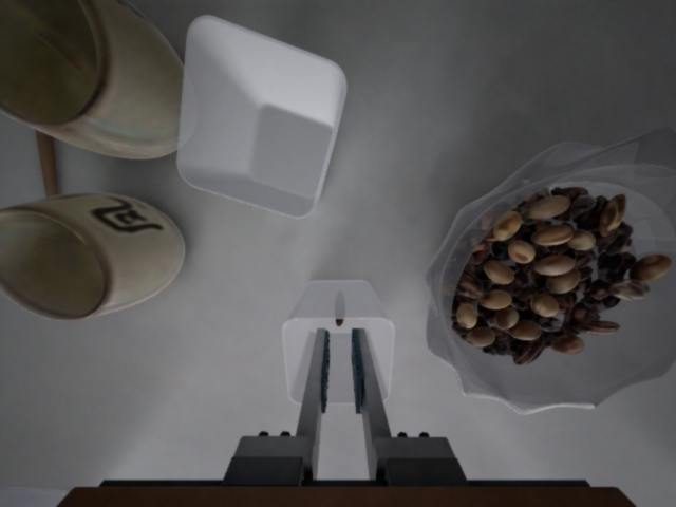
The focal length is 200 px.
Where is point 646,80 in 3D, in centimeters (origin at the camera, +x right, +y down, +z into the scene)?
(20.5, -11.5, 13.5)

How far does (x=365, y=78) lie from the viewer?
135mm

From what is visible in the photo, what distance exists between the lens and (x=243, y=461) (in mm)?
66

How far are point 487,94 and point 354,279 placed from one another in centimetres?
16.0

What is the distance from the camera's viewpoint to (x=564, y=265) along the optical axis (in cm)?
12.9

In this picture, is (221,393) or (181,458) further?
(181,458)

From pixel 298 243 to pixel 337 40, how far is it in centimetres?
13.6

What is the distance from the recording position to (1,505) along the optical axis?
10.43 inches

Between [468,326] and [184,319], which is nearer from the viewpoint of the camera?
[468,326]

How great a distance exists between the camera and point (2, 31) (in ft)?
0.313

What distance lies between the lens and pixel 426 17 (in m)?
0.126

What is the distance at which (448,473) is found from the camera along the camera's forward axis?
63 millimetres

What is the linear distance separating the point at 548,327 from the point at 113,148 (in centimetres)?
29.8

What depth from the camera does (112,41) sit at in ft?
0.273

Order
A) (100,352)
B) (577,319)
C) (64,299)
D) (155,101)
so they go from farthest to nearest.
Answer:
(100,352) → (577,319) → (64,299) → (155,101)

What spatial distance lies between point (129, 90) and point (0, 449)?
17.59 inches

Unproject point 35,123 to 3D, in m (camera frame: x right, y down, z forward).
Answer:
(-0.131, -0.056, 0.088)
